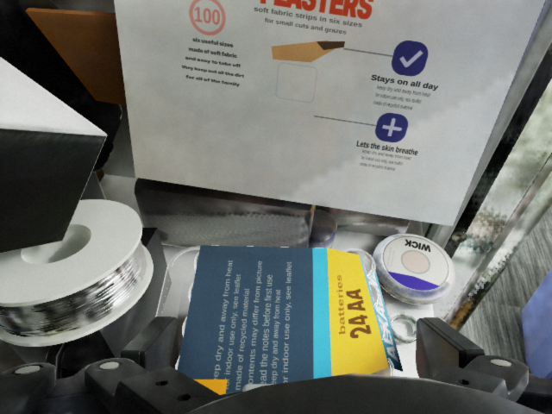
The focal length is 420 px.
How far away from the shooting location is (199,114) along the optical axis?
0.172 metres

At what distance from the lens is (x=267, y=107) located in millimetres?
168

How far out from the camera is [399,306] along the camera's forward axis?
0.215 meters

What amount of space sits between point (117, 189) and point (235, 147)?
121 mm

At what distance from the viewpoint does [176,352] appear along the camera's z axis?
150 millimetres

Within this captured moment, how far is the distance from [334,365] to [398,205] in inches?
3.16

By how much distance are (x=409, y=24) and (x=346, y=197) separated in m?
0.074

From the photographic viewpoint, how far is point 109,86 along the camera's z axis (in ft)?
0.581

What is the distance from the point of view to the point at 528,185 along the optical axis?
197mm

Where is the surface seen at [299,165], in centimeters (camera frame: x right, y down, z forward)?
(1.0, -1.8, 18.1)

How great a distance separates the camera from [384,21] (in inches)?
5.76

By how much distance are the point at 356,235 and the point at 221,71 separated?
0.129 meters

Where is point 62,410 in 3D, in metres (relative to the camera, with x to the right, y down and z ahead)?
(-0.050, 0.048, 0.099)

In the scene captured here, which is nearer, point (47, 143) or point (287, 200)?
point (47, 143)

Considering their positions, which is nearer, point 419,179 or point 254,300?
point 254,300

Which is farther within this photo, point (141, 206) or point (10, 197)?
point (141, 206)

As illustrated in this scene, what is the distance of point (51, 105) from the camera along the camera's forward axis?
13.4cm

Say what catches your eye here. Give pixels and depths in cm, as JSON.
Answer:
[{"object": "small round disc", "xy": [420, 275], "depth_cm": 21.5}]
